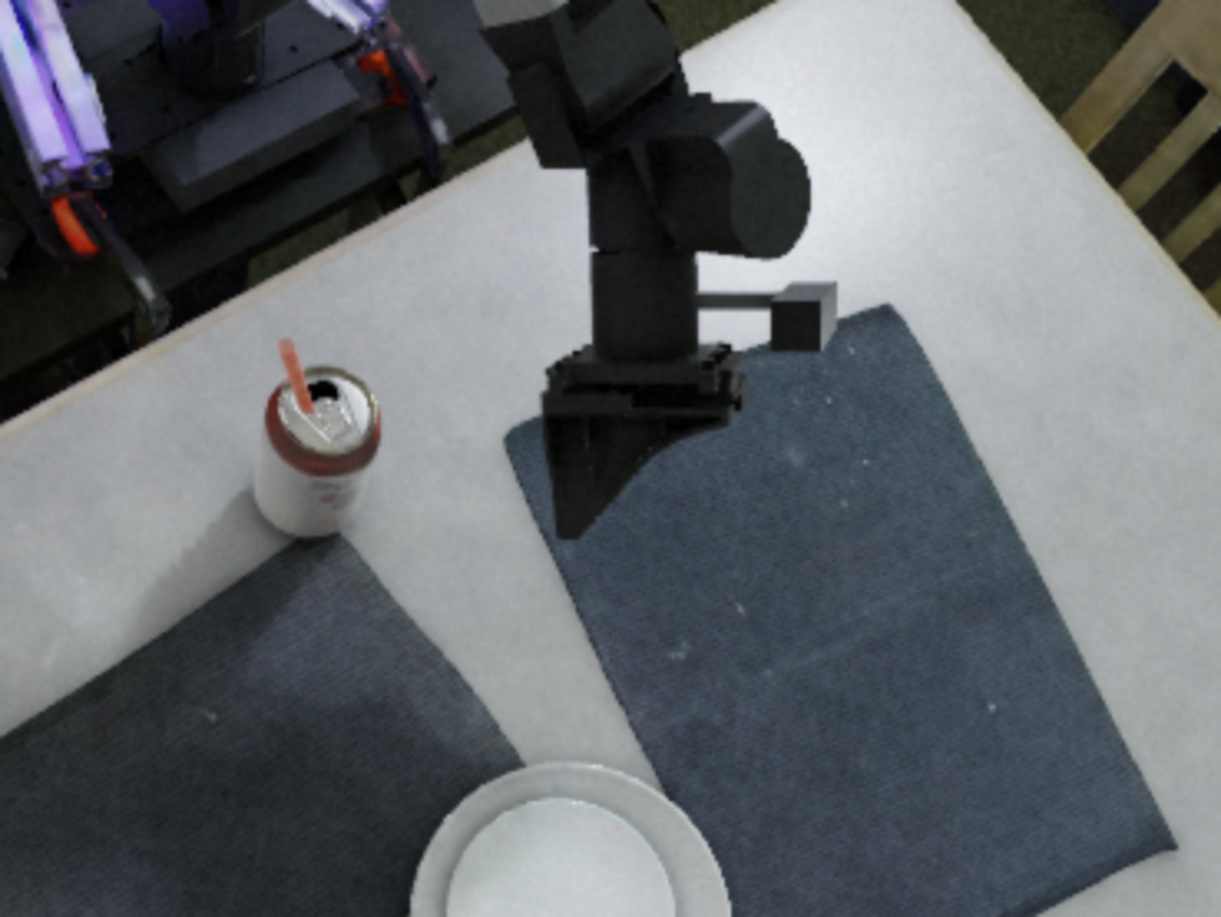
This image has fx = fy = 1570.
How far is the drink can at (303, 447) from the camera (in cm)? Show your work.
Actual size ≈ 6.3 cm
Opposite edges: (261, 440), (373, 460)
Size in pixels = √((373 − 261)² + (460 − 440)²) = 114 px
Distance = focal length × actual size ÷ size in pixels = 1570 × 6.3 ÷ 114 = 86.8 cm
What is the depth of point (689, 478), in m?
1.064
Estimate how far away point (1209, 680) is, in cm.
113.6
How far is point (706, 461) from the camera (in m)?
1.071
